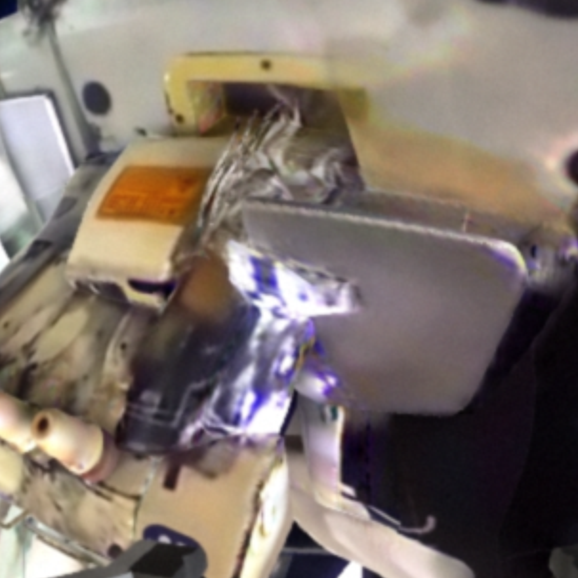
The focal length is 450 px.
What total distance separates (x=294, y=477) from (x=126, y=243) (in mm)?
349

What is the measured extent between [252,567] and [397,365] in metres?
0.130

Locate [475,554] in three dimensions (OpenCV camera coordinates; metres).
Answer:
(0.146, 0.211, 0.292)

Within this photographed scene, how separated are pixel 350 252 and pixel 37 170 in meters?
0.350

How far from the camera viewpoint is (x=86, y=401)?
216 mm

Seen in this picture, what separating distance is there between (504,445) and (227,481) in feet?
0.600

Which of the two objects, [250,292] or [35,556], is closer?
[250,292]

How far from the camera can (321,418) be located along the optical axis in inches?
13.67

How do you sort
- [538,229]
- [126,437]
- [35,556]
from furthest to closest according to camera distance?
[35,556]
[538,229]
[126,437]

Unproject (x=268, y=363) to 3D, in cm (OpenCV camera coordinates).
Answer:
(-1.1, 3.7, 22.3)

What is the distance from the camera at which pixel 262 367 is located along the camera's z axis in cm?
22.2

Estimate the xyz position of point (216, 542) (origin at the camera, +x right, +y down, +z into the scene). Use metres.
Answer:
(-0.036, 0.108, 0.173)

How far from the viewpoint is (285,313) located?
0.224 metres

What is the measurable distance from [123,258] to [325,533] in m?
0.416

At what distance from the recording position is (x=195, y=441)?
0.213 metres

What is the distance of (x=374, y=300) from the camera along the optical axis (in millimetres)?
206

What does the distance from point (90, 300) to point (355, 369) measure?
166 mm

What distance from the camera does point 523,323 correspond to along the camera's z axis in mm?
254

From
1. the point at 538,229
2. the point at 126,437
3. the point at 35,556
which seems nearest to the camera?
the point at 126,437

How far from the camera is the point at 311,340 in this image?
0.242 m

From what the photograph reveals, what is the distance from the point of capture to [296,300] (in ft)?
0.699
